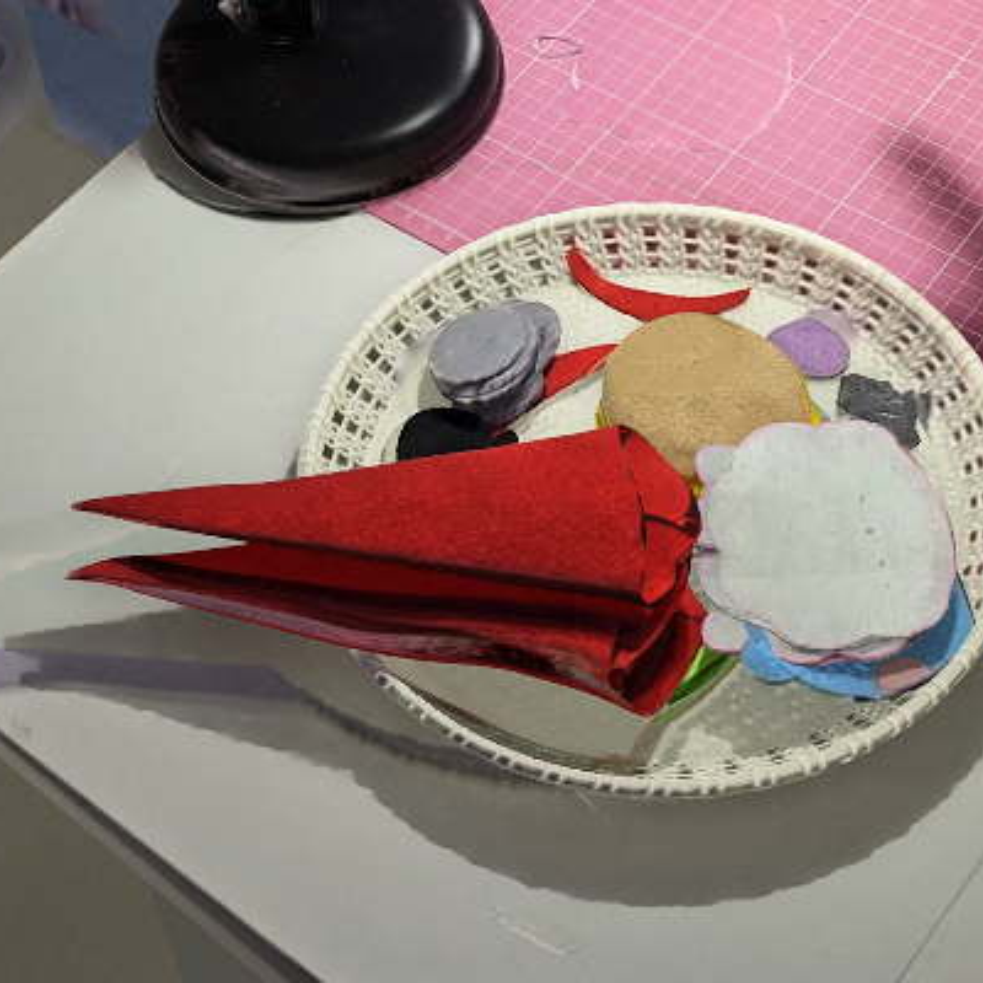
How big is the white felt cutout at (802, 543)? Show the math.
True size ≈ 8.7 cm
Opposite edges: (698, 551), (953, 533)
Apparent size = sqrt((953 - 698)^2 + (551 - 533)^2) = 256 px
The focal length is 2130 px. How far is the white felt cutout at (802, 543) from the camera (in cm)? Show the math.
Distance = focal length * true size / apparent size = 2130 * 8.7 / 256 = 72.4 cm
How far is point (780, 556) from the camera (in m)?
0.737
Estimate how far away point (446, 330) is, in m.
0.816
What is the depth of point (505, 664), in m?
0.709
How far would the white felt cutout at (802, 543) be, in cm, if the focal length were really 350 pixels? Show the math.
Distance = focal length * true size / apparent size = 350 * 8.7 / 256 = 11.9 cm
